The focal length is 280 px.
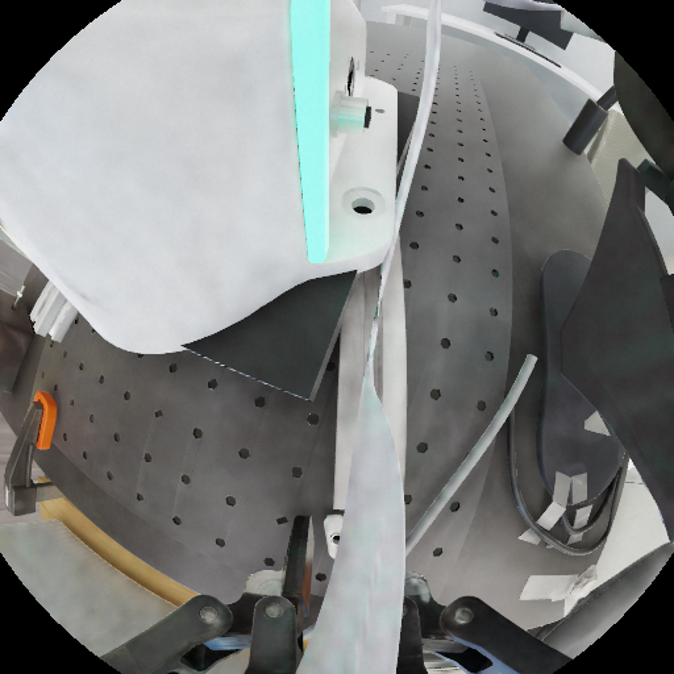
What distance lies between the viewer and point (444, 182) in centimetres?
15.8

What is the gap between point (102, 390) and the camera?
11.9cm

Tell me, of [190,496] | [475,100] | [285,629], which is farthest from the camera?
[475,100]

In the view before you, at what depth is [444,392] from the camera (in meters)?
0.120

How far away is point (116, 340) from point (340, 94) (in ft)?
0.371

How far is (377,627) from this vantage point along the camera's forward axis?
0.034 ft

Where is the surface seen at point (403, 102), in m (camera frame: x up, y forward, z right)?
(0.152, 0.129, 0.043)

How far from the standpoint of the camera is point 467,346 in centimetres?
12.6

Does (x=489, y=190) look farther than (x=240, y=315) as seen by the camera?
Yes

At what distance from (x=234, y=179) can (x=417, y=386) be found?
108 mm

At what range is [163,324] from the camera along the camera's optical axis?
0.239ft

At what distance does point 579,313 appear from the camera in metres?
0.114

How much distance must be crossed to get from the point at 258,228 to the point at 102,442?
0.154m

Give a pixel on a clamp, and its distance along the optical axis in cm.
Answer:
(41, 436), 9.7 cm

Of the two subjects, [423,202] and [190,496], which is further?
[423,202]

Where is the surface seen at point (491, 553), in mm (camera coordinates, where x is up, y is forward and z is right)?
(-123, 105, 88)

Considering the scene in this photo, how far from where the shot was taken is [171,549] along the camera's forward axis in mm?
105

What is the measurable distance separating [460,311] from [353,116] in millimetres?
103
